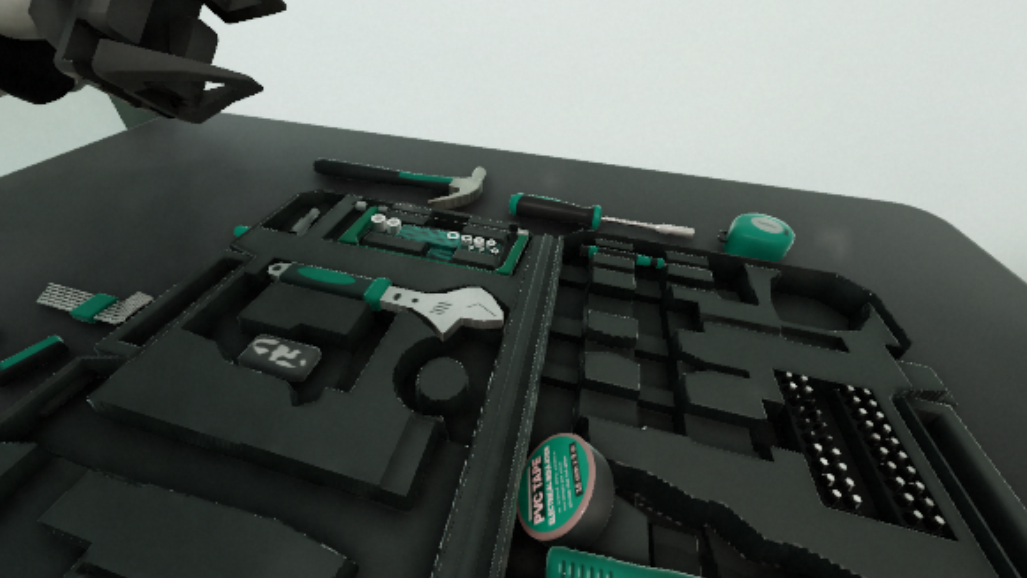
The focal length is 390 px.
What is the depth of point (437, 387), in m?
0.245
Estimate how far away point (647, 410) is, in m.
0.265
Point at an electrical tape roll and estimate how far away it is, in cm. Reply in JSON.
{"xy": [562, 481], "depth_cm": 19.5}
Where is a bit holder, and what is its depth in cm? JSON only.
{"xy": [890, 476], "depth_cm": 21.6}
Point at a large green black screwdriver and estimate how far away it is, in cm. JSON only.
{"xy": [520, 200], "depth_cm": 44.5}
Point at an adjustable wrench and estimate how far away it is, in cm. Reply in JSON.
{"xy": [449, 304], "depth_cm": 29.9}
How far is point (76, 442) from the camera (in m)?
0.226
